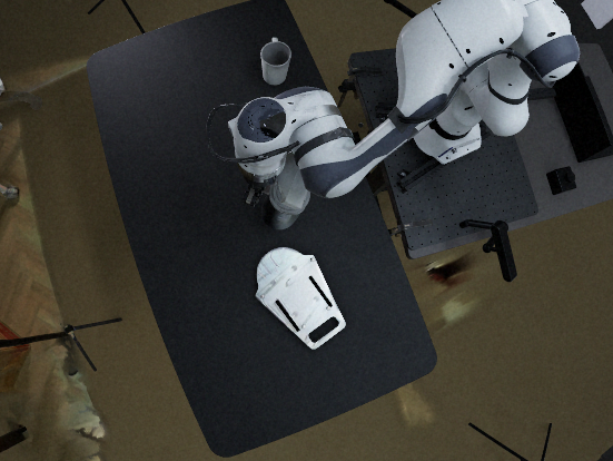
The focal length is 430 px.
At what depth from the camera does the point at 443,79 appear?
53.6 centimetres

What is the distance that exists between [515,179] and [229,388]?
1079mm

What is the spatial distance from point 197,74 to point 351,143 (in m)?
0.770

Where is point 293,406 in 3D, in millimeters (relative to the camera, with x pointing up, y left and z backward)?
(-473, 38, -1080)

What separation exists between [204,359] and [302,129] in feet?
2.344

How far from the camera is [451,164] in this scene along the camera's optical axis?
4.093 ft

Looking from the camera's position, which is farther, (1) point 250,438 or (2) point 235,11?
(2) point 235,11

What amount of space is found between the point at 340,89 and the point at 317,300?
0.678 metres

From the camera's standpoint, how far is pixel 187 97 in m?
1.191

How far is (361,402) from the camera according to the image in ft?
3.607

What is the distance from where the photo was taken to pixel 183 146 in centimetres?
116.5

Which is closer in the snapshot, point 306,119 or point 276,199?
point 306,119

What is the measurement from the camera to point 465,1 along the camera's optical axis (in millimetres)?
482

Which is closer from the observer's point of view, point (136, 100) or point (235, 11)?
point (136, 100)

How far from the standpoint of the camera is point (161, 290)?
3.597ft

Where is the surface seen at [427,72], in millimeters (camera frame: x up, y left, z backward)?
(212, -162, -531)

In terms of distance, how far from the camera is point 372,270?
1162mm

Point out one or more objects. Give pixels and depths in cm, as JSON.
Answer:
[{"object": "metal plate", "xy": [286, 283], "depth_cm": 111.3}, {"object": "white mug", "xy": [276, 50], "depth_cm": 115.2}]
